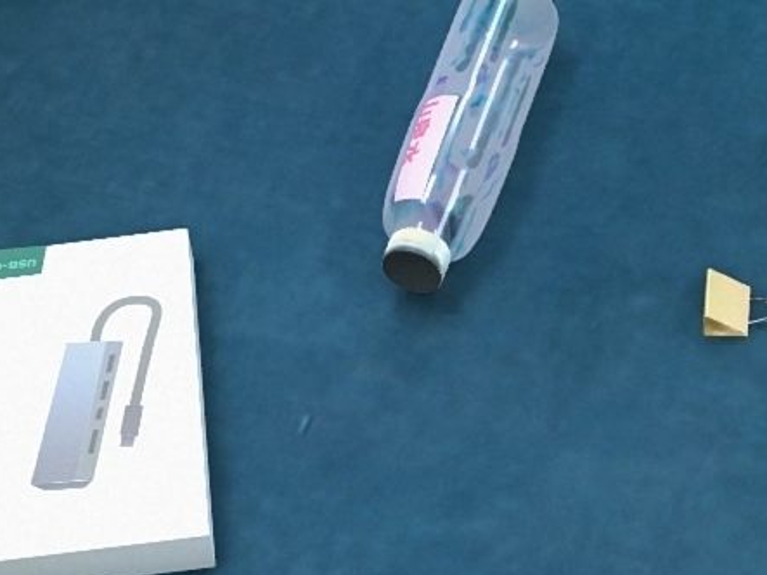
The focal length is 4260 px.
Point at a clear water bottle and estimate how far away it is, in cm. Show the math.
Location: (475, 70)
Edges: (420, 101), (519, 137)
Span in pixels = sqrt((519 - 420)^2 + (137 - 101)^2) = 105 px
Physical span: about 5.2 cm
Distance = focal length * physical span / span in pixels = 4260 * 5.2 / 105 = 211.0 cm
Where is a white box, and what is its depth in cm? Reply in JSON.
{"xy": [94, 378], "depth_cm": 203.8}
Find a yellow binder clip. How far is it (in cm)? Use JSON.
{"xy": [729, 321], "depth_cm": 205.6}
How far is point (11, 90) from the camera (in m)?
2.199
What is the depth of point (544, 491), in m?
2.008
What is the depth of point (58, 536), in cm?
197.8
